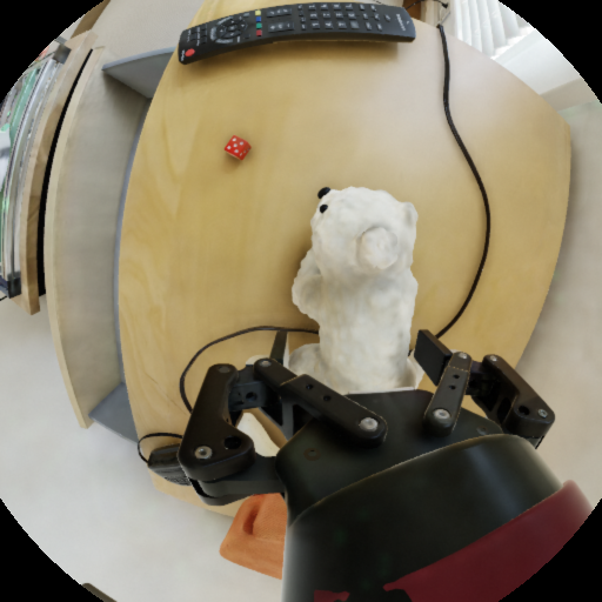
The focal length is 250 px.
Any idea how far the black power cord seen at column 485, row 199 is from pixel column 268, row 477 (centimetres)?
Answer:
25.4 centimeters
Along the viewing direction, how far away is the small red die seen at column 235, row 148 (centimetres)?
Answer:
16.0 centimeters
In this picture, how far from the camera is the black tv remote seen at column 201, row 47 (centimetres)?
Answer:
12.1 centimeters
Tell me how far into the scene the black power cord seen at column 485, row 199 sits, measured from the camera. Report lengths in centimetres.
Answer:
16.9 centimeters
Less than 30 centimeters from the camera: is that where pixel column 503, row 255 is?
Answer:
yes
From this vantage point, how far off is pixel column 201, row 560 (centimetres)?
Answer:
27.0 centimeters
What's the extra depth of pixel column 273, row 556 beyond pixel column 268, row 477 (centimetres)?
Answer:
9.7 centimeters
